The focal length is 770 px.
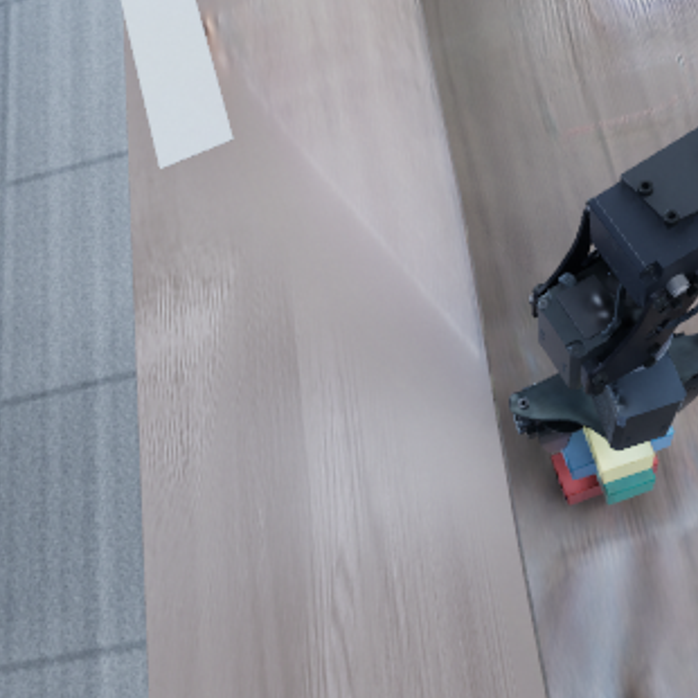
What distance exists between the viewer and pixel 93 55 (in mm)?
1883

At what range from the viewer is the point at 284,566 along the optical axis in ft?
1.290

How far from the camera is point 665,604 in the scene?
1.435ft

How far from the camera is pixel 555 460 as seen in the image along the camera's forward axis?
46.6 cm

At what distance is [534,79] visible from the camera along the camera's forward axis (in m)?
0.618

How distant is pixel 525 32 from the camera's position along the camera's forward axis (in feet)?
2.092

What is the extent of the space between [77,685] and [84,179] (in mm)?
1013

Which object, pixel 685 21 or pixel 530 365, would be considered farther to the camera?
pixel 685 21

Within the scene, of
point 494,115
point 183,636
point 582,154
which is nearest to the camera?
point 183,636

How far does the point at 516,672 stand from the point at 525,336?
0.261 m

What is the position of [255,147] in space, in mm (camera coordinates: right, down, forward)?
(-53, -120, 504)

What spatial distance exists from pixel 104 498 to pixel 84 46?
1.041 metres

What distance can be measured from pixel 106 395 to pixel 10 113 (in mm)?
745

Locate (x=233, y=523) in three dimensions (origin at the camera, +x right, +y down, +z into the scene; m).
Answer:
(-0.060, 0.094, 0.412)

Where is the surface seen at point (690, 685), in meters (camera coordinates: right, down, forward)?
(0.204, 0.202, 0.415)

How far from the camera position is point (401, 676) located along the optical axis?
35.2 centimetres

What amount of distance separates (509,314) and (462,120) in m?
0.172

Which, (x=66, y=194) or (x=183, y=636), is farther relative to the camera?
(x=66, y=194)

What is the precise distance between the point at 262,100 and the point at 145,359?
179mm

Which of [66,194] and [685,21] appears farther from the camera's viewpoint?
[66,194]

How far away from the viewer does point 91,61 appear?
187.8 centimetres

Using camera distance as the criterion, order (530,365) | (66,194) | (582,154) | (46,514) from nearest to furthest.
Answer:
(530,365) → (582,154) → (46,514) → (66,194)

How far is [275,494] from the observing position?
41.0 centimetres
